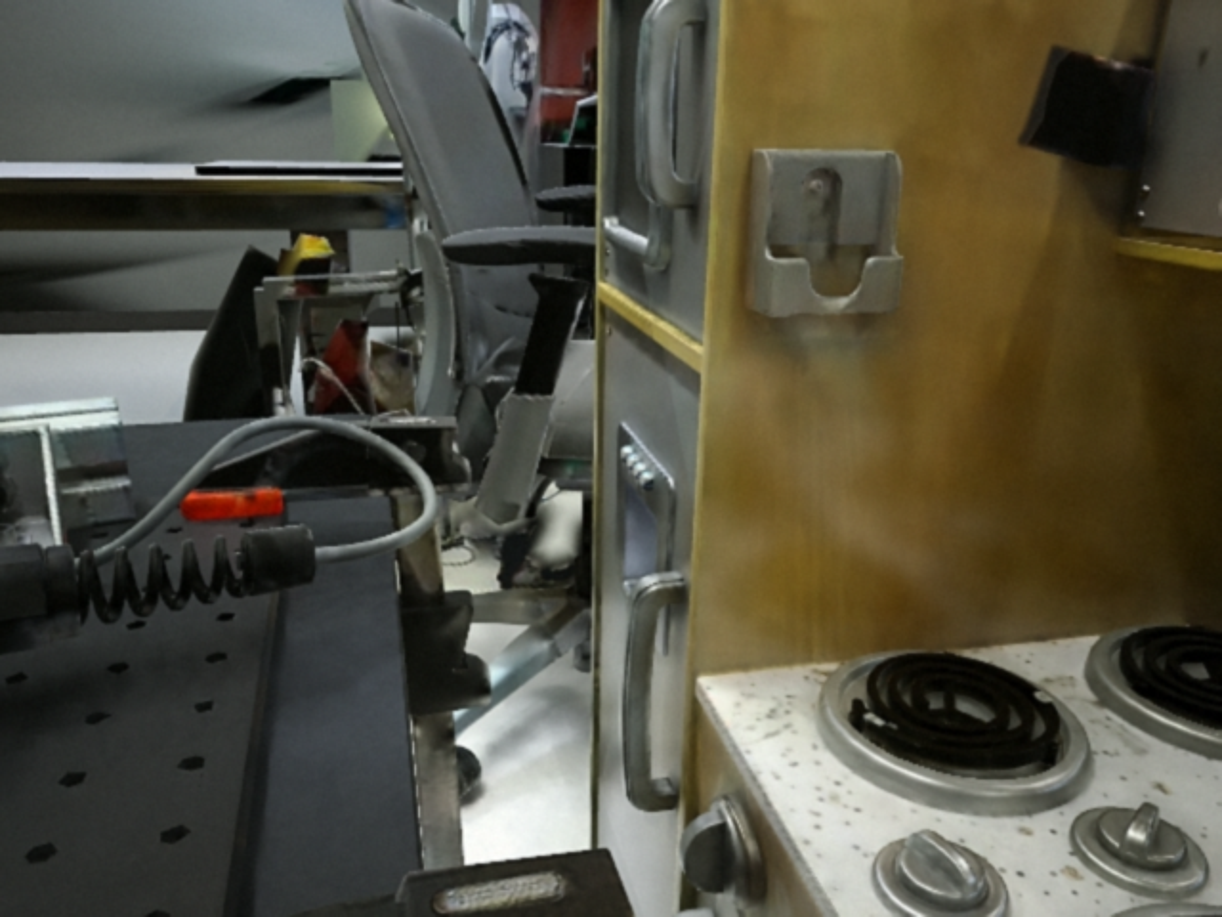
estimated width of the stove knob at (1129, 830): 1.4 in.
